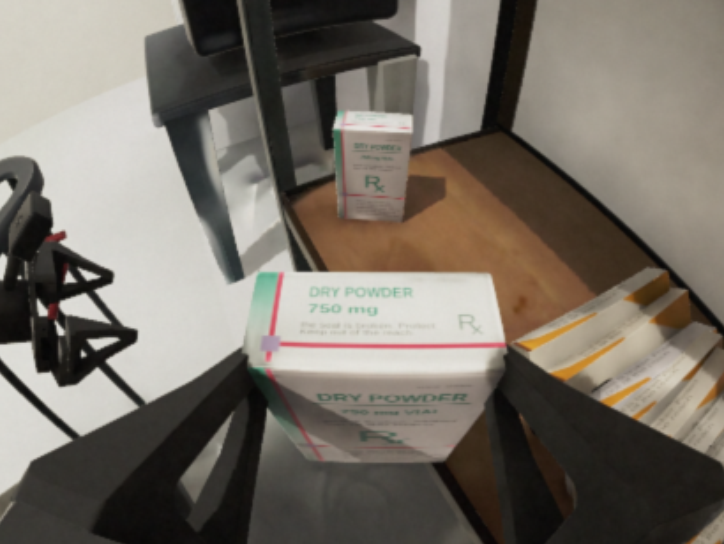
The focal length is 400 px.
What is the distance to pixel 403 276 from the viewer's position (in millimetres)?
111

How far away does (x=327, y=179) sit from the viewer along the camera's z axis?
17.86 inches

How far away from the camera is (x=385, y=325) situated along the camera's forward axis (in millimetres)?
101

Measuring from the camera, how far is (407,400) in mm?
106

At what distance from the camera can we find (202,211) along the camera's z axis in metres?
0.635

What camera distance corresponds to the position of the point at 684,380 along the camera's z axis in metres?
0.192

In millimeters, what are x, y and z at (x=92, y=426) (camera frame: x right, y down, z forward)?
(-517, 296, 608)

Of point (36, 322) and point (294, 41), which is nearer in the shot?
point (36, 322)

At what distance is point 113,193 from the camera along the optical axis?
3.459ft

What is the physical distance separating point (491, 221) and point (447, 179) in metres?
0.081

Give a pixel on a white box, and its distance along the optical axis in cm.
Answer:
[361,159], 34.8 cm

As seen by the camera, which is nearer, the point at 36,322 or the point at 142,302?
the point at 36,322

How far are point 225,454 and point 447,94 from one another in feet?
2.164

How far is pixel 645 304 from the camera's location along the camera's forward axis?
24.7 cm

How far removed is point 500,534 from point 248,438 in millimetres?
218

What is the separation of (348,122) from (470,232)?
16.5 cm

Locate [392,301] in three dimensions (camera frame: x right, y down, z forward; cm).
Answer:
(0.8, 0.8, 10.6)

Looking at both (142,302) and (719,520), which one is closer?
(719,520)
